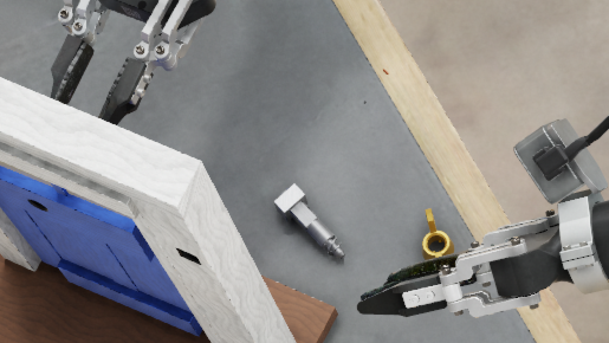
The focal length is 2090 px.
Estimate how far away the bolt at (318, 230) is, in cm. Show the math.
Actual size ~ 6.3 cm
Edges: (281, 192), (343, 255)
Apparent size = sqrt((343 - 281)**2 + (255 - 192)**2) = 88 px
Depth = focal length * actual size / apparent size = 2090 * 6.3 / 88 = 149.6 cm
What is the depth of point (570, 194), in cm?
125.0
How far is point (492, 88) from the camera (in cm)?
228.5
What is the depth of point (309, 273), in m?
1.477
